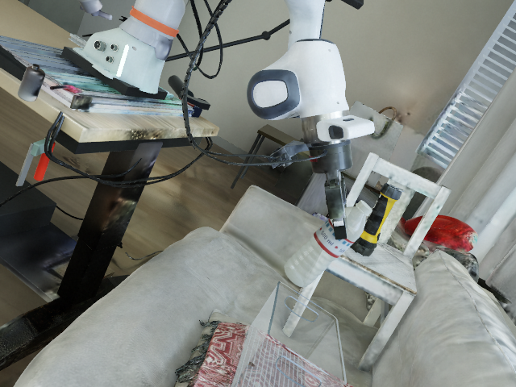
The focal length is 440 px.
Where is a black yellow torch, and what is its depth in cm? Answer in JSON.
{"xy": [378, 218], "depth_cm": 118.8}
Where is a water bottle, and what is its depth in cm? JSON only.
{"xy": [314, 265], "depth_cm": 82.7}
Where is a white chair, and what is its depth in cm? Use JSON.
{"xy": [393, 271], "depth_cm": 119.8}
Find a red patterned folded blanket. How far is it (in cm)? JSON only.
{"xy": [216, 361], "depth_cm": 81.4}
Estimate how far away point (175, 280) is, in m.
1.083
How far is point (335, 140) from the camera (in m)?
0.741
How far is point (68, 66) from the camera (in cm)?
104.4
